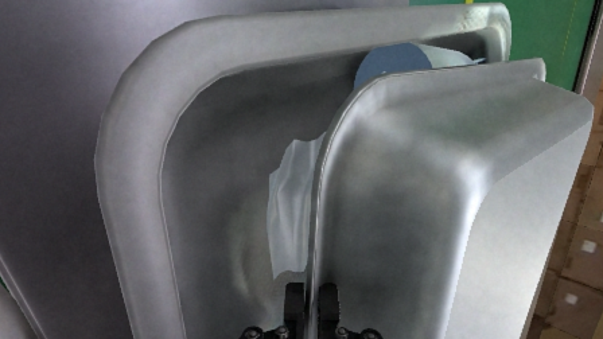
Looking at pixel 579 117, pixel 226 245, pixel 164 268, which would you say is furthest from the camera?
pixel 579 117

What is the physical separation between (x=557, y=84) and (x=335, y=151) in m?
0.809

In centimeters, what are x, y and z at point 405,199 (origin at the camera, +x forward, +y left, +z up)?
(13.8, -3.7, -1.1)

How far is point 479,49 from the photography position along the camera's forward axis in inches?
10.46

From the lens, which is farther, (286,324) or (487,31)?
(487,31)

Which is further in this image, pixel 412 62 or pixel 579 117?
pixel 579 117

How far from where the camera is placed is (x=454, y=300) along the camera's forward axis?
150mm

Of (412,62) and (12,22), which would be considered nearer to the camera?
(12,22)

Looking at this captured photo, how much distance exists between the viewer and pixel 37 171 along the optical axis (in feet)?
0.402

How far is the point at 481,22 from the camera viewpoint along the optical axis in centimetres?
22.0

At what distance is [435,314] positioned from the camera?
0.147 m

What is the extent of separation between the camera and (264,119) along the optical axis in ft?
0.602

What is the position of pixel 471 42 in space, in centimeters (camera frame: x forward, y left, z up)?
(26.3, -11.3, 8.3)

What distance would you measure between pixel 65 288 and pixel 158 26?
0.318ft

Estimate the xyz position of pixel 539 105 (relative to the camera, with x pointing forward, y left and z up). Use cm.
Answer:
(21.3, -12.8, 3.4)

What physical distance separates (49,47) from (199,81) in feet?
0.172

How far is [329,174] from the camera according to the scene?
0.476 feet

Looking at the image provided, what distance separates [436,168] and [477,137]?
2.6 centimetres

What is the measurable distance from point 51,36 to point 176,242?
0.087 metres

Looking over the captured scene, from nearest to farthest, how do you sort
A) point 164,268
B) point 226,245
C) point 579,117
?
point 164,268, point 226,245, point 579,117

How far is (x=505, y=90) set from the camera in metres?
0.228

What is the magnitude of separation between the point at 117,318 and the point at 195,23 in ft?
0.400

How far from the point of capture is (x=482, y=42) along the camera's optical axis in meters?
0.260
